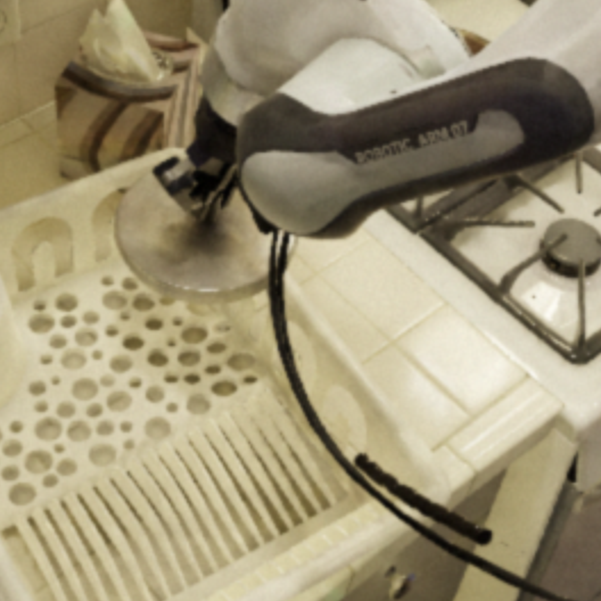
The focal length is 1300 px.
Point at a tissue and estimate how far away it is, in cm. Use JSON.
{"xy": [117, 55], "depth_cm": 125.4}
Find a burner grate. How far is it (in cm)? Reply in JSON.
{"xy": [556, 342], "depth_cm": 130.2}
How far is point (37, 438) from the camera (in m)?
1.129
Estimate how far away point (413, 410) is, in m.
1.225
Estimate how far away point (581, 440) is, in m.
1.263
